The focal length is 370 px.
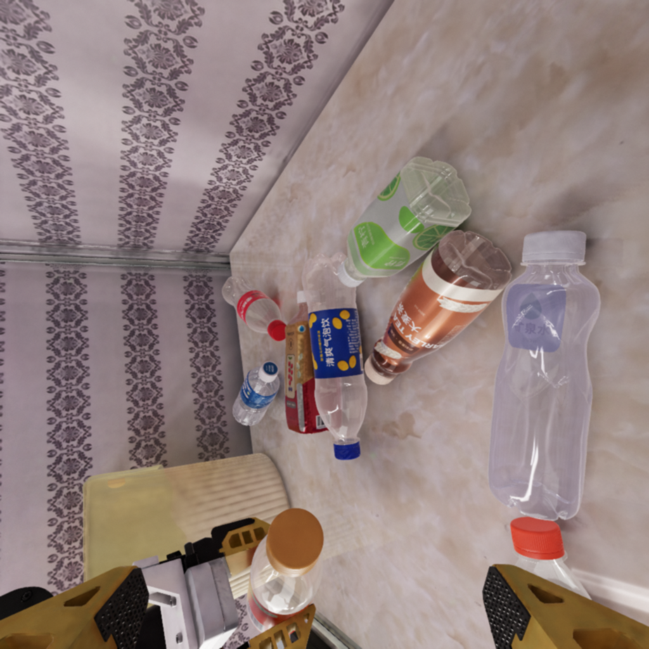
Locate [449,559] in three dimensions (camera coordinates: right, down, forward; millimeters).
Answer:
(116, 218, 340)

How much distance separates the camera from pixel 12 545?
0.630 meters

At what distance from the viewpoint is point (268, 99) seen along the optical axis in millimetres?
489

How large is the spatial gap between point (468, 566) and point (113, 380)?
0.727 meters

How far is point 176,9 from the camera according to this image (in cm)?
36.8

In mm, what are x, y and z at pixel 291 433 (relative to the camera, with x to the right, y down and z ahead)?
(-56, 186, 627)

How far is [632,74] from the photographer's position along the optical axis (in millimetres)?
210

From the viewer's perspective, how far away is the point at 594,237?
0.754 ft

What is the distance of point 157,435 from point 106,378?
15.9 cm

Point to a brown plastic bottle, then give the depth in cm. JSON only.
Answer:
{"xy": [433, 295], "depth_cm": 26.5}

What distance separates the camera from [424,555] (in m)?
0.368

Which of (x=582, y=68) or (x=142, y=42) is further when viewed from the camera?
(x=142, y=42)

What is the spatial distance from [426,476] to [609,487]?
16.1cm

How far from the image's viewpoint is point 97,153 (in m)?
0.533

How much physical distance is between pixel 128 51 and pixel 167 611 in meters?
0.524

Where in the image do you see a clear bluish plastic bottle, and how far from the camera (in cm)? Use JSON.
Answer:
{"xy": [530, 430], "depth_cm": 21.6}

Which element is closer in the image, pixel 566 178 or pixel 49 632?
pixel 49 632

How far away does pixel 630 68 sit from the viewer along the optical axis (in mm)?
211

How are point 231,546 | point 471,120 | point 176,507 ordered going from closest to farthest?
point 471,120 < point 231,546 < point 176,507

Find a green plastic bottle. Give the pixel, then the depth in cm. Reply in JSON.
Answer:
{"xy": [381, 227], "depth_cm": 31.6}
